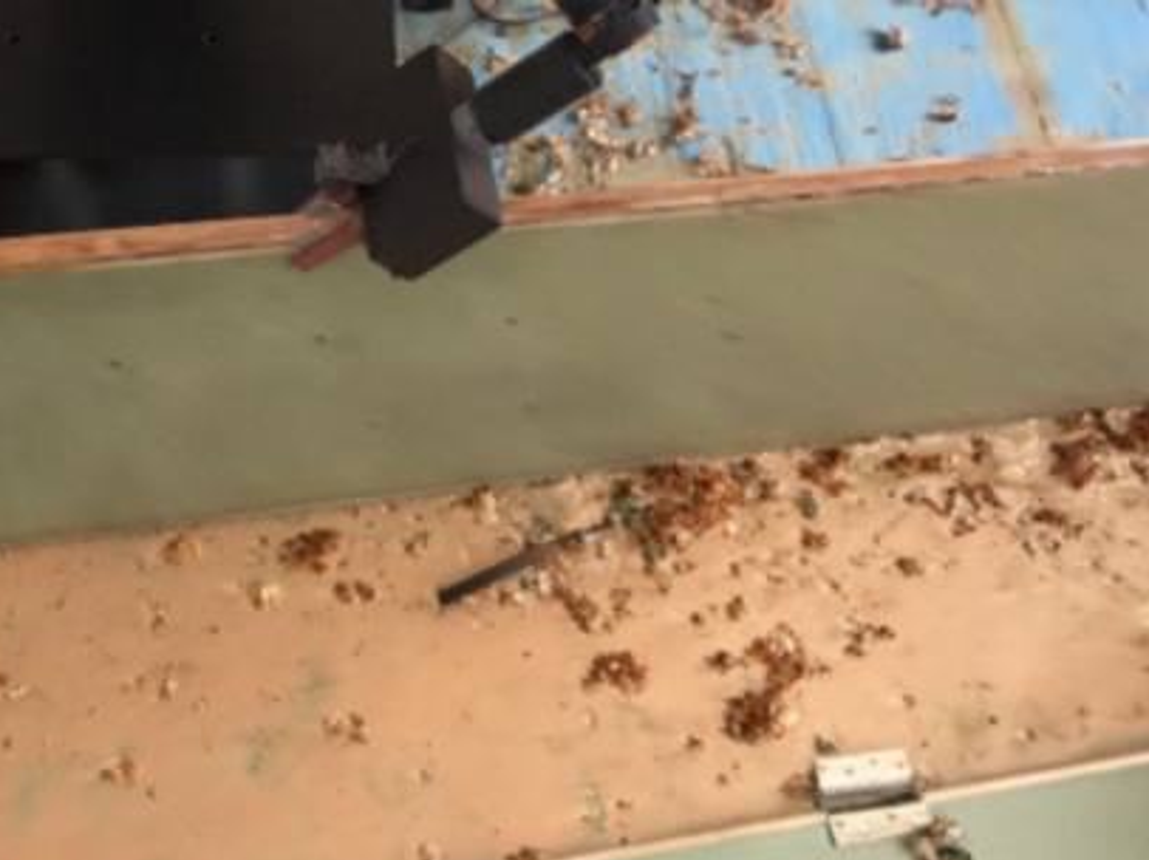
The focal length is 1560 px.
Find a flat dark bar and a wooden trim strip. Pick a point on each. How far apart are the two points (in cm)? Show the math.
Flat dark bar: pixel (479, 581), depth ≈ 147.2 cm
Wooden trim strip: pixel (935, 176), depth ≈ 123.1 cm
Difference in the image plane ≈ 50.9 cm
Depth difference = 147.2 − 123.1 = 24.1 cm
Distance = √(difference in the image plane² + depth difference²) = √(50.9² + 24.1²) = 56.3 cm
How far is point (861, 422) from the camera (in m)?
1.58
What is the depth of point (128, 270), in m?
1.13
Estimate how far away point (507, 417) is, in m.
1.43
